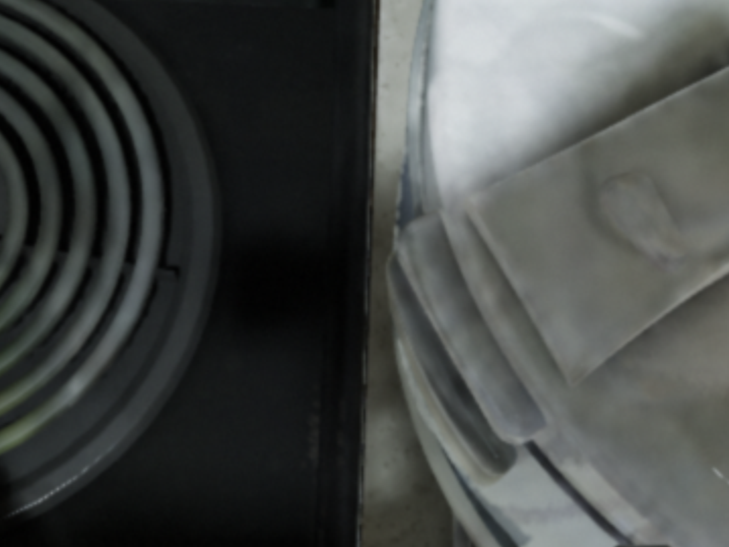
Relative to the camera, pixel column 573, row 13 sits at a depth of 24 cm.
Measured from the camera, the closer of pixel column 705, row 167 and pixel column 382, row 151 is pixel column 705, row 167.
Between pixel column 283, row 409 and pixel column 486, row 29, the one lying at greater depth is pixel column 283, row 409.
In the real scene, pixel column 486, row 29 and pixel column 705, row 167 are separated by 6 cm, point to point.
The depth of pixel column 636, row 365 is 22 cm.
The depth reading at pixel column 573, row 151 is 22 cm.
